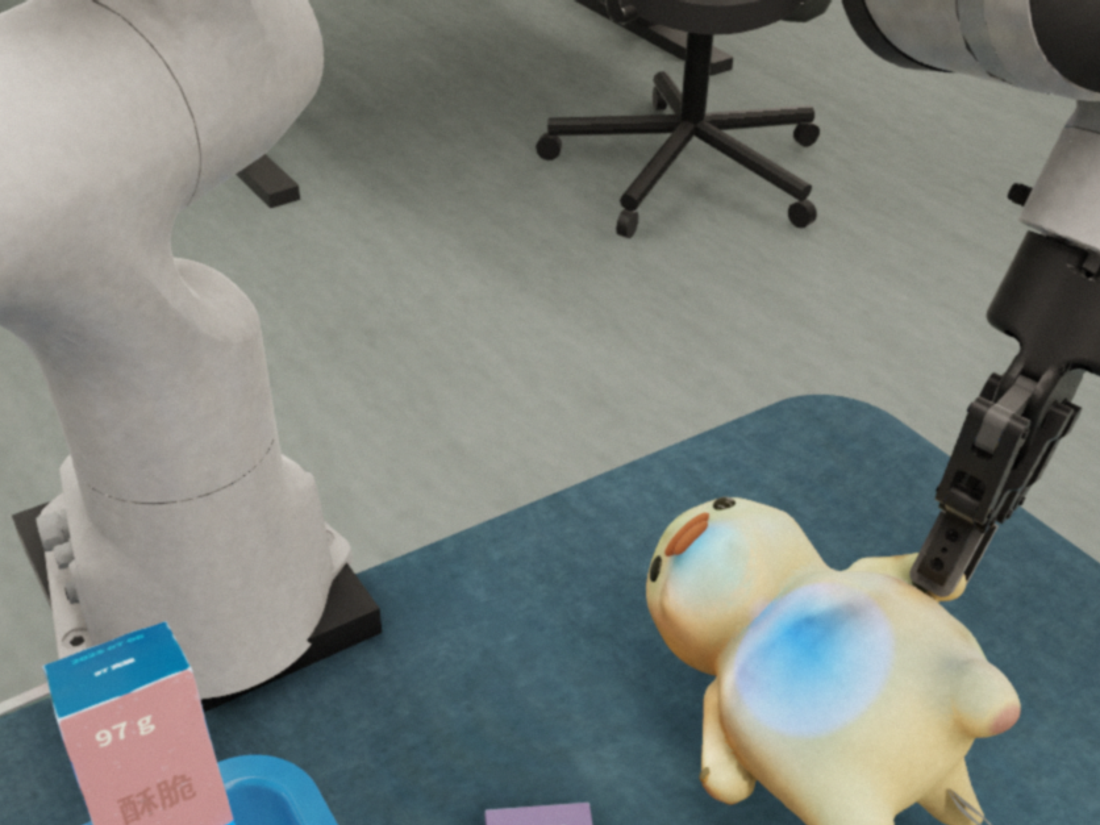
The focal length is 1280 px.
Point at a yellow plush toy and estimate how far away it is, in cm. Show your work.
Location: (816, 640)
Edge pixels: (659, 631), (990, 735)
Size in pixels = √((990 - 659)² + (735 - 631)²) = 347 px
Actual size ≈ 17.2 cm
Distance = focal length × actual size / size in pixels = 1280 × 17.2 / 347 = 63.4 cm
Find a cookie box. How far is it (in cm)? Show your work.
Location: (166, 745)
Edge pixels: (72, 768), (207, 729)
Size in pixels = √((207 - 72)² + (768 - 729)²) = 141 px
Actual size ≈ 5.3 cm
Distance = focal length × actual size / size in pixels = 1280 × 5.3 / 141 = 48.1 cm
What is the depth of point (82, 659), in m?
0.53
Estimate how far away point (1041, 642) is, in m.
0.80
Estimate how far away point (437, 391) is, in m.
2.19
